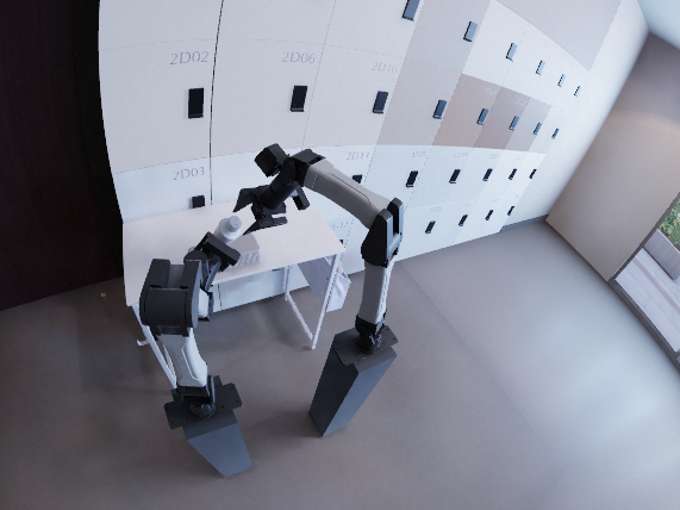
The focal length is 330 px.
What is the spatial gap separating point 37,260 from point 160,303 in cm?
172.6

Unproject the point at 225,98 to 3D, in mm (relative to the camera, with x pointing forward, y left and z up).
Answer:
(987, 401, 535)

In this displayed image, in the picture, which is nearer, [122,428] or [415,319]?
[122,428]

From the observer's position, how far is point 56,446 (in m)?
0.96

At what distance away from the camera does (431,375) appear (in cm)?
174.2

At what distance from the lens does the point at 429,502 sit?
1.20 metres

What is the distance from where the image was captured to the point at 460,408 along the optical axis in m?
1.61

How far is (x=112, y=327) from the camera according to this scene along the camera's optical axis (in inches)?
59.81

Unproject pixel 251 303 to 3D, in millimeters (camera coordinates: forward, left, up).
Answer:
(1869, 525, -282)

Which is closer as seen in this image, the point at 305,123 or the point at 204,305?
the point at 204,305

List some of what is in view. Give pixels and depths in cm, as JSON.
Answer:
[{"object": "locker door", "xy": [344, 75], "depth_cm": 113.5}]

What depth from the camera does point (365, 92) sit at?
123.3 centimetres

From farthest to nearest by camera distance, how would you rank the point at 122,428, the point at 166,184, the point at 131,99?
the point at 122,428 > the point at 166,184 > the point at 131,99

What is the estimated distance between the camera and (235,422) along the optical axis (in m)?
0.70

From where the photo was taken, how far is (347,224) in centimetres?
180.0

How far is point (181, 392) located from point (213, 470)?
881 mm

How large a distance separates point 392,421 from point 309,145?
4.523 ft

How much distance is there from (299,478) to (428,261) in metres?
1.81
